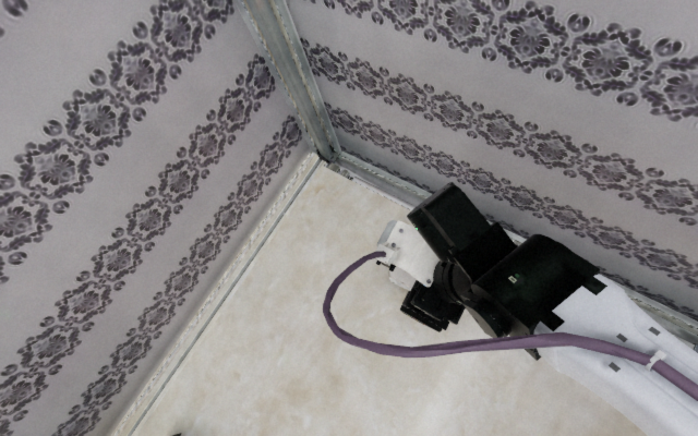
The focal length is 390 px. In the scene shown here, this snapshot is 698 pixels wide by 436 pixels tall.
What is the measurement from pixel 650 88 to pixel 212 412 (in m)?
0.658

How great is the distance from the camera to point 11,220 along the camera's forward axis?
13.78 inches

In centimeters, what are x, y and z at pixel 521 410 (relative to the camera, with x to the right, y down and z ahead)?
(23.2, 25.8, 51.8)

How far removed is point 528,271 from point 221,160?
42.4cm

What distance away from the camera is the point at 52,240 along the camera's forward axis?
39.1 centimetres

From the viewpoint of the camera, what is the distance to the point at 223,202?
23.21 inches

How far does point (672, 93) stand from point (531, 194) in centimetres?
24.0

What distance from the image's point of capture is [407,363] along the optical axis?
563 millimetres

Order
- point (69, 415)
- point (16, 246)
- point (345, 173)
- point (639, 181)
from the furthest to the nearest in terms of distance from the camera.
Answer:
point (345, 173)
point (69, 415)
point (639, 181)
point (16, 246)

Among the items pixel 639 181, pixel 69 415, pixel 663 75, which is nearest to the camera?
pixel 663 75

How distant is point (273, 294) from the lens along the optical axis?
2.081 ft

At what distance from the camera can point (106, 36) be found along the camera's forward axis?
346 millimetres

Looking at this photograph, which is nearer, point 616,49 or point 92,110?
point 616,49

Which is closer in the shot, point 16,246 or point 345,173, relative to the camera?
point 16,246

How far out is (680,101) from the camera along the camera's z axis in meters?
0.295

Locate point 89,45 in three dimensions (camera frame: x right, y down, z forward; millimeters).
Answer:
(-227, -151, 338)

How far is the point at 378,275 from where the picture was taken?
61.5cm

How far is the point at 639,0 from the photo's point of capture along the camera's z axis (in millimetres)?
250

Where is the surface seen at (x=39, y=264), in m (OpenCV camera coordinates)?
(-0.313, 0.047, 0.391)

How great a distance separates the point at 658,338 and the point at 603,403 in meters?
0.359

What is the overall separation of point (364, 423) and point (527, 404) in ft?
0.728

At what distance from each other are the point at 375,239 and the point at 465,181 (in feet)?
0.552
